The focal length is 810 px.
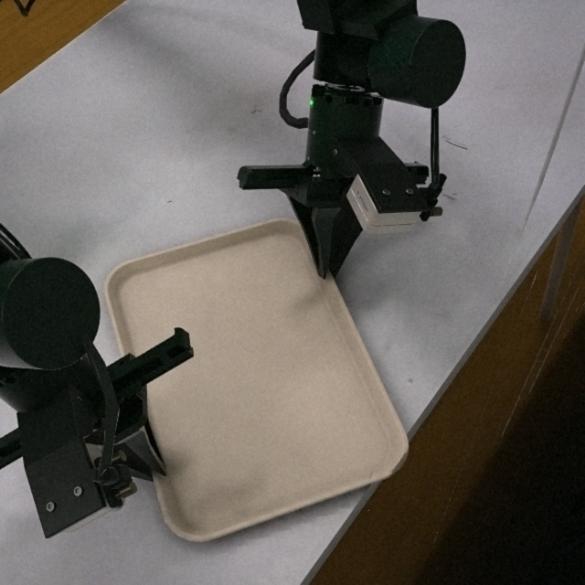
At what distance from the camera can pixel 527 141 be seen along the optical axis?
784 millimetres

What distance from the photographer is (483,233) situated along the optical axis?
72.1cm

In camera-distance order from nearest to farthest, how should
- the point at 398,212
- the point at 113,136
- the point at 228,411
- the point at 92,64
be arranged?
the point at 398,212
the point at 228,411
the point at 113,136
the point at 92,64

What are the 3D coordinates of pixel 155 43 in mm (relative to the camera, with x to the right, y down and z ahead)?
(-148, -270, 880)

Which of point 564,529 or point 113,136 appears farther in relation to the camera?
point 564,529

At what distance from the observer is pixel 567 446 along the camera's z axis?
138.8 centimetres

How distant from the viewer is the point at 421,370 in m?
0.644

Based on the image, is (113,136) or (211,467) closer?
(211,467)

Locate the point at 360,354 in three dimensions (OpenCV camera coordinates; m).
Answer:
(0.054, 0.049, 0.643)

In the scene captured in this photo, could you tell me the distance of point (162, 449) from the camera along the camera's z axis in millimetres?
608

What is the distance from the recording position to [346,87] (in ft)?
2.097

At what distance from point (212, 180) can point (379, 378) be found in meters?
0.262

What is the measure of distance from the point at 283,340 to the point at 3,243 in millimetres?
272

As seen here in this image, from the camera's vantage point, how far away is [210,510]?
580 millimetres

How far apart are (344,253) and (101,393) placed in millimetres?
248

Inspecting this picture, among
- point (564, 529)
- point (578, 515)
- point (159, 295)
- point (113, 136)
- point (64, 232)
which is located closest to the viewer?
point (159, 295)

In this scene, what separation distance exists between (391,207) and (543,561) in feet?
2.924

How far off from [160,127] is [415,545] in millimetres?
820

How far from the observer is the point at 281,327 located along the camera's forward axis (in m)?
0.667

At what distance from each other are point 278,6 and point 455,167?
30.1 cm

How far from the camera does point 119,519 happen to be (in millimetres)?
581

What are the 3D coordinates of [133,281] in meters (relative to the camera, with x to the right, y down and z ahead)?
(-0.136, -0.010, 0.697)
